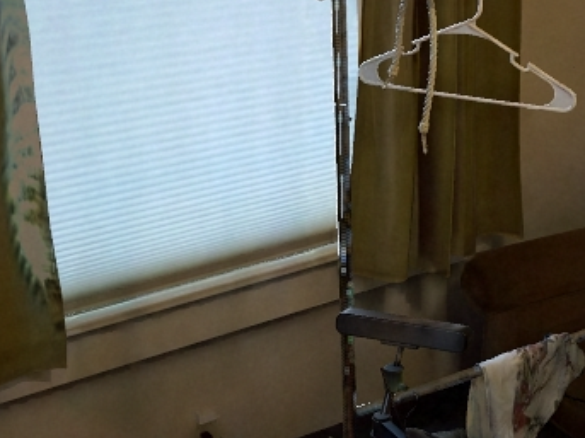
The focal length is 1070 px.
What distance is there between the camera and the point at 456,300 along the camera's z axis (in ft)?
10.999

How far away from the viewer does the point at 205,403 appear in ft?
9.689

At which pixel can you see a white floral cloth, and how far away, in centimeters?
[543,379], 218.6 centimeters

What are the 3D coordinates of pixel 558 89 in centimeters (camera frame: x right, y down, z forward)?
(45.4, -22.1, 181.0)

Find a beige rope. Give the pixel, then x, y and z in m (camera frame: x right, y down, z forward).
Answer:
[432,79], at (0.238, -0.237, 1.806)

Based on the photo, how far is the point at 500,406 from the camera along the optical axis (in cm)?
210.9

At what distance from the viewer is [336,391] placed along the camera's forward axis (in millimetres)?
3195

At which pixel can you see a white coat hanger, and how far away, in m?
[563, 94], 1.809 m

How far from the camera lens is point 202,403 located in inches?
116.03

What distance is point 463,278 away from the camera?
309.9 cm

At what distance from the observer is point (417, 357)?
10.928 feet

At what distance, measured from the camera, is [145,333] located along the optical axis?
273.5 cm
